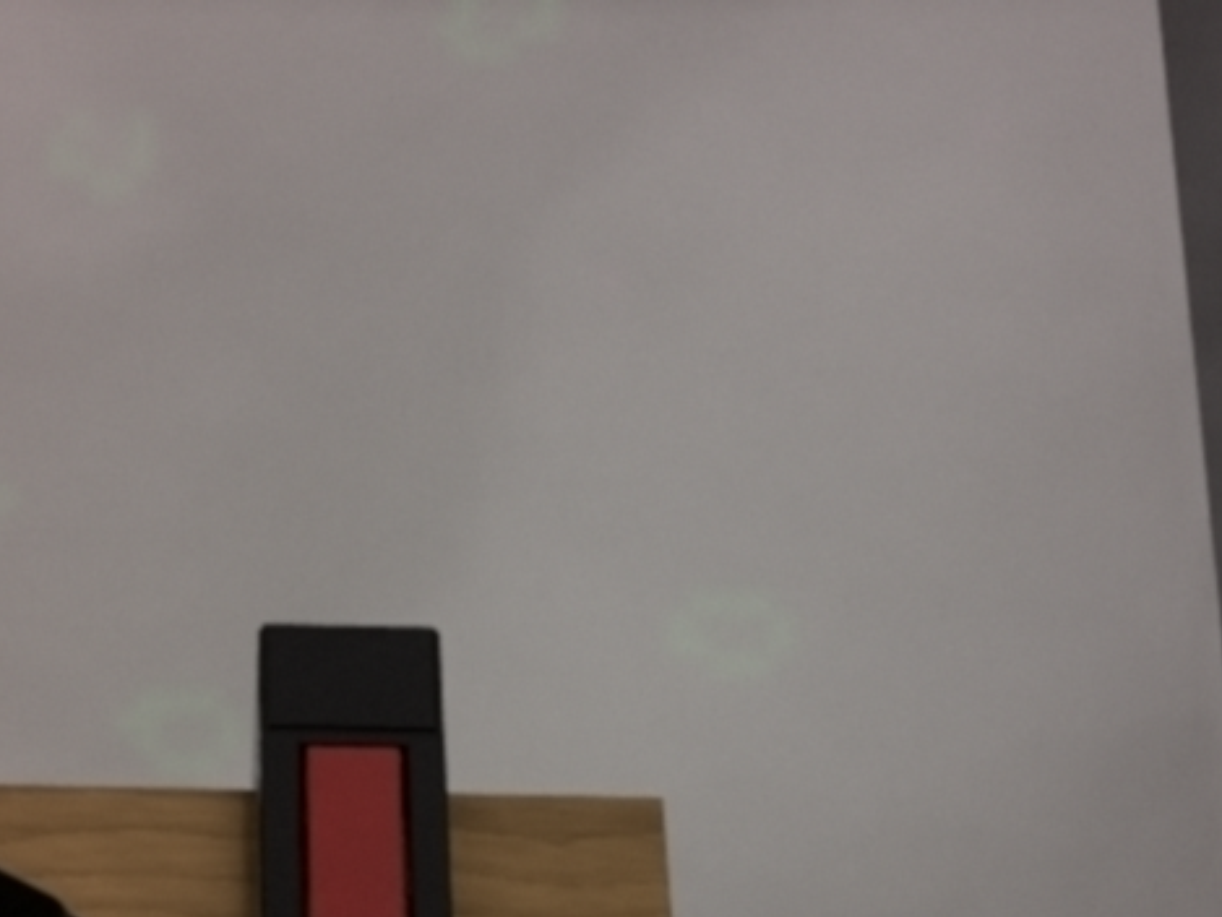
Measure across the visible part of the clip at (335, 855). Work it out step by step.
Actual span ≈ 1.6 cm
Opposite edges: (261, 857), (450, 852)
Span in the image = √((450 − 261)² + (857 − 852)²) = 189 px
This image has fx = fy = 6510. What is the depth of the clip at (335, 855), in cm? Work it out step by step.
Distance from the camera = focal length × actual span / span in the image = 6510 × 1.6 / 189 = 55.1 cm
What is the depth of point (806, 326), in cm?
74.6
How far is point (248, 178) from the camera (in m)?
0.760
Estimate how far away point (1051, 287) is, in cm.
75.3
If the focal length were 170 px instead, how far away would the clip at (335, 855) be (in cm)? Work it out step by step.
Distance from the camera = focal length × actual span / span in the image = 170 × 1.6 / 189 = 1.4 cm
